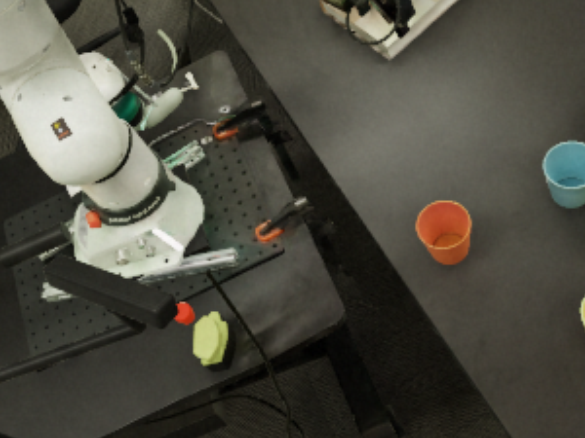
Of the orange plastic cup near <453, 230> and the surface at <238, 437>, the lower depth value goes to the orange plastic cup near <453, 230>.
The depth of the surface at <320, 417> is 1.90 m.
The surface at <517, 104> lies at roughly 1.29 m from the camera.
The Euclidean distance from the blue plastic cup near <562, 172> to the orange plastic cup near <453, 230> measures 0.18 m.
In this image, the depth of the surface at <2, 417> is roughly 1.27 m.
